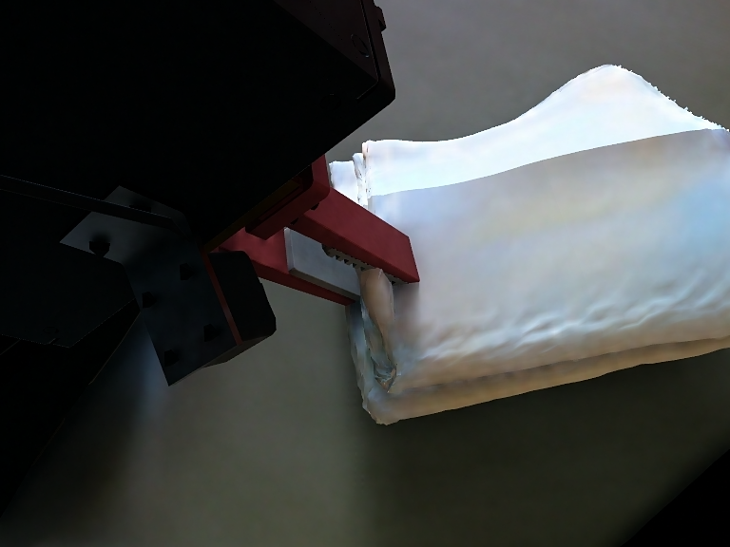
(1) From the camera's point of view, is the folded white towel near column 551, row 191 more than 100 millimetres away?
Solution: Yep.
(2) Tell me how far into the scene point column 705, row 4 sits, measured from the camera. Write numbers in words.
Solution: Three hundred seventy-eight millimetres.
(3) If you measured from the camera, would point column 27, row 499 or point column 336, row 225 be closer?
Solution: Point column 336, row 225.
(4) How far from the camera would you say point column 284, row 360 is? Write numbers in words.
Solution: Two hundred eighty-six millimetres.
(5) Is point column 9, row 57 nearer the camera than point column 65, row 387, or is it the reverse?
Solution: Point column 9, row 57.
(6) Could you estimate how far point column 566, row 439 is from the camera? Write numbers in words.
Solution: Two hundred fifty-nine millimetres.
